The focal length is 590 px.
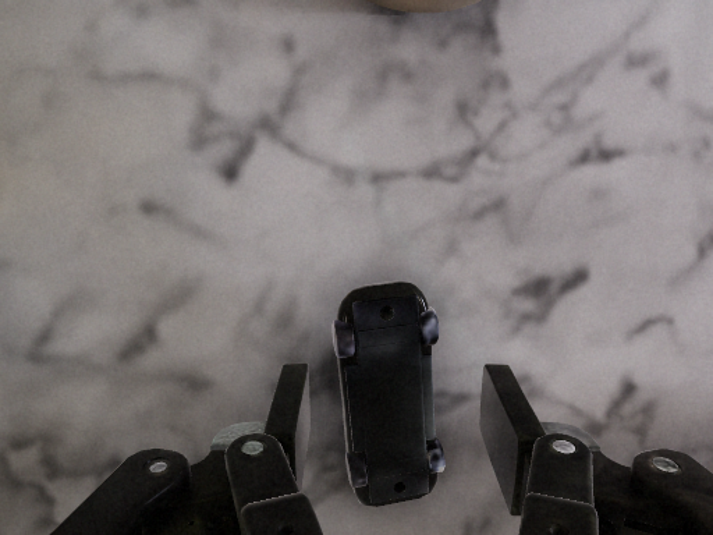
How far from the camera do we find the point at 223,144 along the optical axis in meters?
0.17

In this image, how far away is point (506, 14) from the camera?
18.0 cm

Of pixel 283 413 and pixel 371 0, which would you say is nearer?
pixel 283 413

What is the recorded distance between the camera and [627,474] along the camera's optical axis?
12.3cm

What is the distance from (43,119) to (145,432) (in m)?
0.10

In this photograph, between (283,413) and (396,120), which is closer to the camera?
(283,413)

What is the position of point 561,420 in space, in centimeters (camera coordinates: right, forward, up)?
(7.0, 20.2, -5.2)

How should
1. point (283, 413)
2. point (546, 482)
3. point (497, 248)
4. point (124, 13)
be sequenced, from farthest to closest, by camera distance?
point (497, 248), point (124, 13), point (283, 413), point (546, 482)

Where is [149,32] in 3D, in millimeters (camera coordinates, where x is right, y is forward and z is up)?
(-58, 164, 65)

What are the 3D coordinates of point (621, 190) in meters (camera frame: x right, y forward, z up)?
(0.087, 0.194, 0.025)

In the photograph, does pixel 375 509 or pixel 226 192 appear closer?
pixel 226 192

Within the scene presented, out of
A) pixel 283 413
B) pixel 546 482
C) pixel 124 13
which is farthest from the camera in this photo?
pixel 124 13

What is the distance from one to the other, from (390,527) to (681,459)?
0.347 ft

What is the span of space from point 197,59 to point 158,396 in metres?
0.10

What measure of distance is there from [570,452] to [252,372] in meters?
0.10

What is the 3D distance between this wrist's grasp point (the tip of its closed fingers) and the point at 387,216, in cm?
5.2

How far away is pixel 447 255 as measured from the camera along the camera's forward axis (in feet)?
0.61

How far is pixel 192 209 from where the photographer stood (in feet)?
0.57

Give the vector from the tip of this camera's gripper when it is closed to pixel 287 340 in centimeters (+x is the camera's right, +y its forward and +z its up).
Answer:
(-3.2, 1.0, 1.3)

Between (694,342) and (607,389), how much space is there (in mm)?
35

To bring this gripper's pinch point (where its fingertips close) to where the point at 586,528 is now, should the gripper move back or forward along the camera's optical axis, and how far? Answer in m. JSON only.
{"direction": "back", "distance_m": 0.077}

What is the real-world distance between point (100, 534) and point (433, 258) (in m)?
0.12

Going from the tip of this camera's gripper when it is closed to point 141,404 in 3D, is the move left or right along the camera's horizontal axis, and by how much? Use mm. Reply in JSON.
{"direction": "left", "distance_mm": 76}

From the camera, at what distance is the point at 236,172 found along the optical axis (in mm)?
173

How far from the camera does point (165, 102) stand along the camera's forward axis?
16.7cm

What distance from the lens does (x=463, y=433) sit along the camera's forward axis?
196mm

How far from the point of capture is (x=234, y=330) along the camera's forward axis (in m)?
0.18
